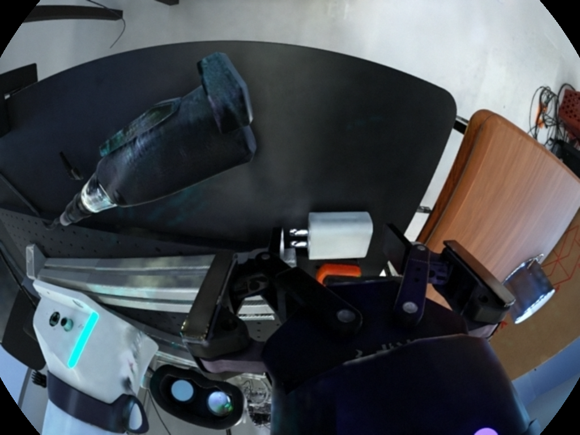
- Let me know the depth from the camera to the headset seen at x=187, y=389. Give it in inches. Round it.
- The headset seen at x=187, y=389 sits about 13 inches away.
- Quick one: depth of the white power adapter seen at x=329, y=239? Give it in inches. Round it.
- Close to 7 inches.
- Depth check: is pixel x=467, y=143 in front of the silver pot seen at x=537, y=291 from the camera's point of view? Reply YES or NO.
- YES
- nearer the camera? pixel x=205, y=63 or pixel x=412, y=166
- The closer one is pixel x=205, y=63.
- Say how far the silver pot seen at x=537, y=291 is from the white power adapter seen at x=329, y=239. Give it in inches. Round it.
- About 14 inches, straight-line.
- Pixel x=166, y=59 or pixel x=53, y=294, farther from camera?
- That's pixel x=53, y=294.
